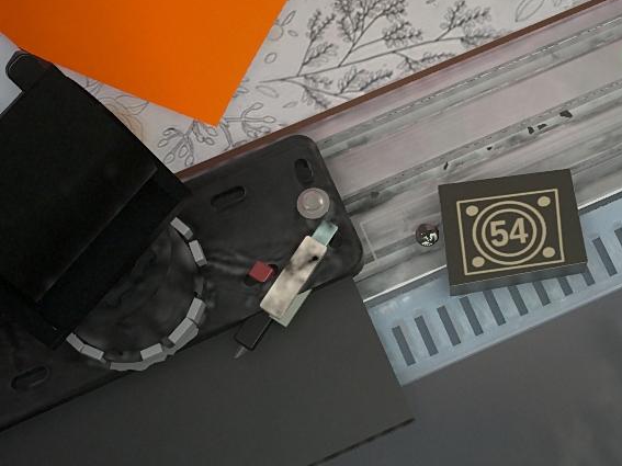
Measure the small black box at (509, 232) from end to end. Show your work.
True size ≈ 6.0 cm
Edges: (443, 241), (580, 223)
Size in the image = √((580 − 443)² + (241 − 223)²) = 138 px
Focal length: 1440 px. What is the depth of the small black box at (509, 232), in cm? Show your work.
Depth = focal length × true size / size in the image = 1440 × 6.0 / 138 = 62.6 cm
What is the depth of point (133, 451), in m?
0.615
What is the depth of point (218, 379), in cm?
62.4
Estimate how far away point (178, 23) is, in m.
0.699
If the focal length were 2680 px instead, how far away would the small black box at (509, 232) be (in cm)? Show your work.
Depth = focal length × true size / size in the image = 2680 × 6.0 / 138 = 116.5 cm
